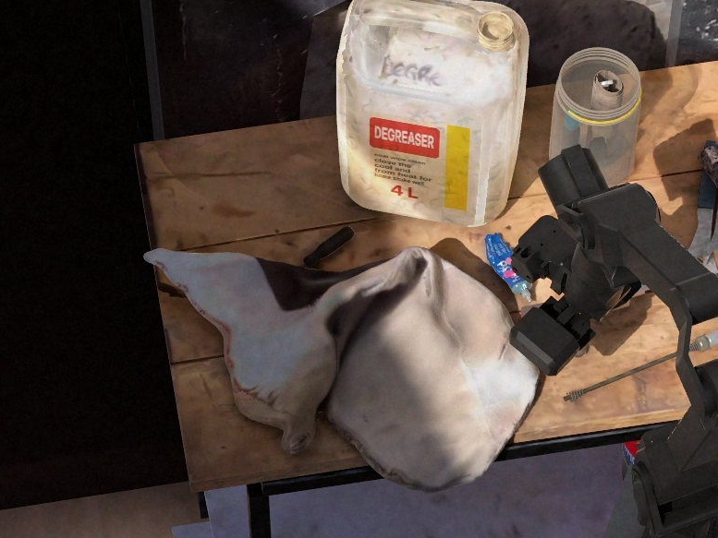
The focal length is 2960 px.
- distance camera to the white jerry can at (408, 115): 3.0 meters
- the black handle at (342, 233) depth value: 3.1 meters
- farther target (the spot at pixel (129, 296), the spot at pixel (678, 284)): the spot at pixel (129, 296)
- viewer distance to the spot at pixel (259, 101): 3.3 meters
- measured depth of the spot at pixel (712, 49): 3.3 meters
